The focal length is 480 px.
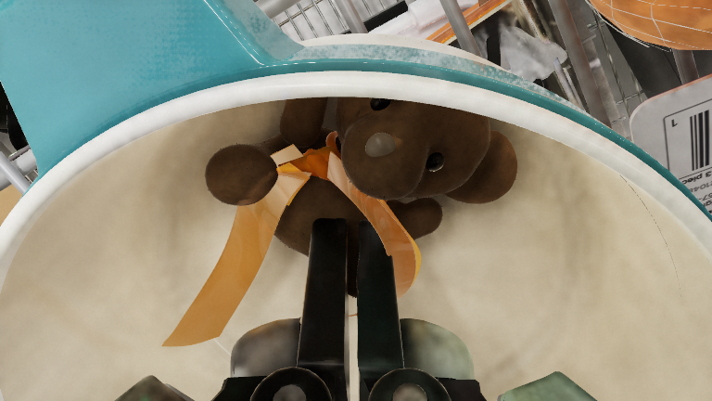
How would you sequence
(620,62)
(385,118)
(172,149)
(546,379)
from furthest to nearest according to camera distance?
(620,62)
(172,149)
(385,118)
(546,379)

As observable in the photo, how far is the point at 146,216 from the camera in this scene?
0.392ft

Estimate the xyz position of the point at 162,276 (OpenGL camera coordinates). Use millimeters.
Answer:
(-53, -21, -131)

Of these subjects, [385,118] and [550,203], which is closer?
[385,118]

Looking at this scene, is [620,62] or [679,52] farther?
[620,62]

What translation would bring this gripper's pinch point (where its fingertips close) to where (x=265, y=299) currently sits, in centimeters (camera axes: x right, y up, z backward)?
(-2.5, -1.6, -2.6)

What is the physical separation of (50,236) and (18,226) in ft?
0.05

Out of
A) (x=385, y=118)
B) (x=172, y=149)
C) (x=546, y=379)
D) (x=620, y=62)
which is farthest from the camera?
(x=620, y=62)

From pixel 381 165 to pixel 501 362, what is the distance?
88 mm

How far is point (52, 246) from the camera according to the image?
8.0 cm

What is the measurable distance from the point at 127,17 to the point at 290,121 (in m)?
0.04

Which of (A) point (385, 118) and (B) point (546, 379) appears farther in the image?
(A) point (385, 118)

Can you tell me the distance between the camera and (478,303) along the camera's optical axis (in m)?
0.13

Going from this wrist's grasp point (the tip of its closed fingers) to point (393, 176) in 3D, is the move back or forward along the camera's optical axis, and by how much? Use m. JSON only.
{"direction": "back", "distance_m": 0.026}

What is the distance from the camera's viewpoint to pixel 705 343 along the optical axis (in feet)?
0.26

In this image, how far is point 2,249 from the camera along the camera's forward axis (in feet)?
0.21

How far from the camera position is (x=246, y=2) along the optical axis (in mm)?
61

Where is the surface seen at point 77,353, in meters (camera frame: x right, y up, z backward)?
(-0.058, -0.032, -0.100)

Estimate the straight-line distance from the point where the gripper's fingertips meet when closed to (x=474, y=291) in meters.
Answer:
0.04

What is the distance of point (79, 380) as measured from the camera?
101mm

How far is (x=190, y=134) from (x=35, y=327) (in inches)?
1.98

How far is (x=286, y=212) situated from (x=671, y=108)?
75 millimetres

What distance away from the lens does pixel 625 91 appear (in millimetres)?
823

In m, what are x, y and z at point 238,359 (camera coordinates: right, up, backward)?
(-0.019, -0.026, -0.080)

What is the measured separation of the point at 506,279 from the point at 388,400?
0.234ft

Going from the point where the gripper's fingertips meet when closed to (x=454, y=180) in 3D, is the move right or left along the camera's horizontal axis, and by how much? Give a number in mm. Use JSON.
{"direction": "right", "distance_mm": 21}

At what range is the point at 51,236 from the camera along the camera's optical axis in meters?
0.08
